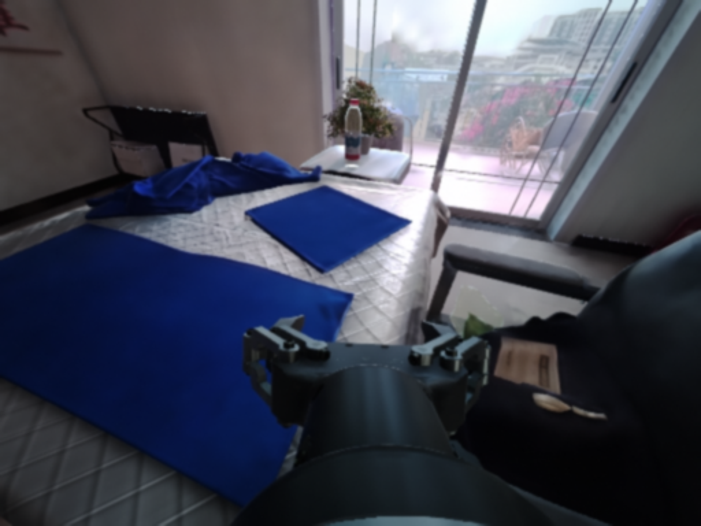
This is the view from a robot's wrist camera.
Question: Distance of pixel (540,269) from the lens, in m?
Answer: Roughly 0.613 m.

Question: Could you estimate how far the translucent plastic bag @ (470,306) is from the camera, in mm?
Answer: Roughly 638 mm.

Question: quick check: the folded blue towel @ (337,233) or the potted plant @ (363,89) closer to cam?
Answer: The folded blue towel.

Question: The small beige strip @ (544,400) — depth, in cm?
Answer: Roughly 38.1 cm.

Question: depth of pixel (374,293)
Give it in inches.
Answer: Roughly 17.4 in.

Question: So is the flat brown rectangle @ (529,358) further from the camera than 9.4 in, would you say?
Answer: Yes.

